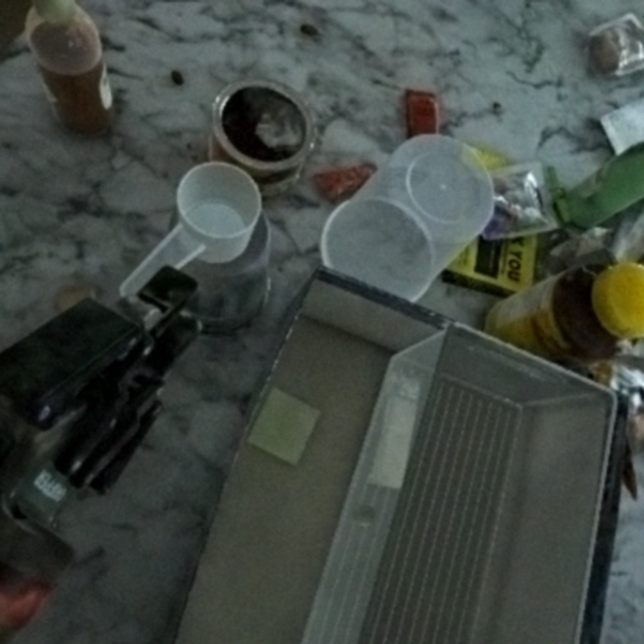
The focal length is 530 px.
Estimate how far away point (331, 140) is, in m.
0.528
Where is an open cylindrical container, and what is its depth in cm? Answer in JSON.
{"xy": [256, 115], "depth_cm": 48.8}
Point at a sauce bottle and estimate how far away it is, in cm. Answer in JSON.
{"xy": [79, 106], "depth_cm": 41.4}
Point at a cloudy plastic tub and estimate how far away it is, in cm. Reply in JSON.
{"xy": [365, 240], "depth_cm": 42.2}
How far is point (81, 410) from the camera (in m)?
0.230
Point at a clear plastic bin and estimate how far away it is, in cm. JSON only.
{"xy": [453, 424], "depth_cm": 49.1}
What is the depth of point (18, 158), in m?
0.436
